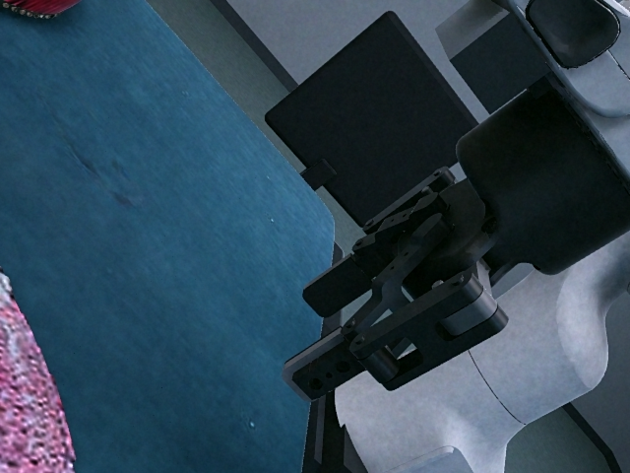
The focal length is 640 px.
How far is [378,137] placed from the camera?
1.734 meters

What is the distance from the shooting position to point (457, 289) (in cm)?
23.9

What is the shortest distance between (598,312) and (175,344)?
0.362 meters

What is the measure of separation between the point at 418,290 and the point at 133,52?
612 mm

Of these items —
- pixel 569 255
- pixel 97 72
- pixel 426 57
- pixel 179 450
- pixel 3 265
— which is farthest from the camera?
pixel 426 57

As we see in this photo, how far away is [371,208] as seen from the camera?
1832mm

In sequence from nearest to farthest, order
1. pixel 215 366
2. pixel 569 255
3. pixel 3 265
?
pixel 569 255, pixel 3 265, pixel 215 366

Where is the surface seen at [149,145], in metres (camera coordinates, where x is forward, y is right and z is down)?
(0.675, -0.174, -0.095)

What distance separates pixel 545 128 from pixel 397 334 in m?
0.100

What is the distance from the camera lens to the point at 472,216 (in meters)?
0.283

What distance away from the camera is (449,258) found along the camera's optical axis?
267mm

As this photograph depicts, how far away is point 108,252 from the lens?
1.689ft

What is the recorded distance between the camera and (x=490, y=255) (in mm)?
264

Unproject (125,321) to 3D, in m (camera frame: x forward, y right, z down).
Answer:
(0.482, -0.142, 0.064)

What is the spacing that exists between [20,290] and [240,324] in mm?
233

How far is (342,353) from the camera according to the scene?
0.919 ft

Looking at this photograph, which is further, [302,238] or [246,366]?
[302,238]

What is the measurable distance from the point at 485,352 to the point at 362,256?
263 millimetres

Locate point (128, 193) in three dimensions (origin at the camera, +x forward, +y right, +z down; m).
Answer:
(0.589, -0.170, -0.039)

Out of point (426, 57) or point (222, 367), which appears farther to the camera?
point (426, 57)

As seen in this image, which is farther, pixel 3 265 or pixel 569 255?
pixel 3 265

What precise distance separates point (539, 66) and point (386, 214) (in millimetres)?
151

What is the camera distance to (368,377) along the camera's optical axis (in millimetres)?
634
